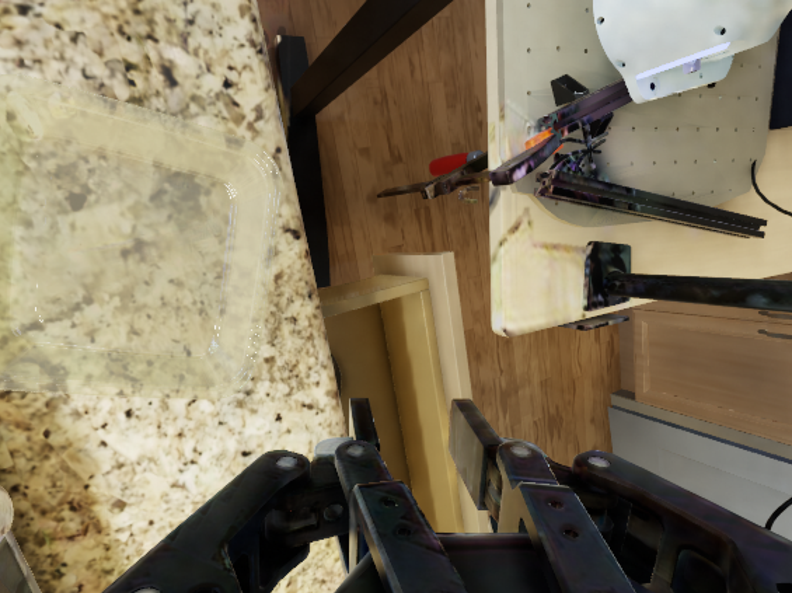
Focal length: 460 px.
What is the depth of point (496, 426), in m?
1.725
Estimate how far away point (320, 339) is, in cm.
38.4
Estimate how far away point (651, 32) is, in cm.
42.0
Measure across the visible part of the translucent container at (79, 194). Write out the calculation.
Physical span ≈ 16.5 cm
Edge pixels: (97, 395), (127, 102)
Apparent span = √((127 − 97)² + (395 − 102)²) = 295 px
